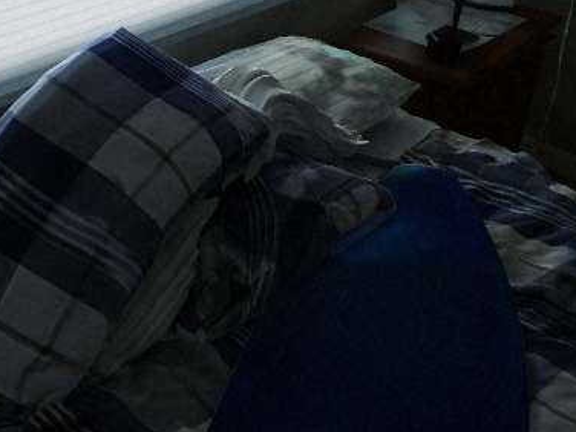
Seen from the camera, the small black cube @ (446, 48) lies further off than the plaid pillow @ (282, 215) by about 85.9 cm.
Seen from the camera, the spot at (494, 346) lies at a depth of 111.8 cm.
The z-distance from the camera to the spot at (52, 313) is 96.2 cm.
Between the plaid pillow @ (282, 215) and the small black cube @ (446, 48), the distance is 105.5 cm.
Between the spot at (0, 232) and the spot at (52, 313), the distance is 12.4 cm.
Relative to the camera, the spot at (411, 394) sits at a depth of 103.7 cm.
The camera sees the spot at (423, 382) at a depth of 105.6 cm.
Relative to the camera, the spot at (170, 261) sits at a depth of 115.5 cm.
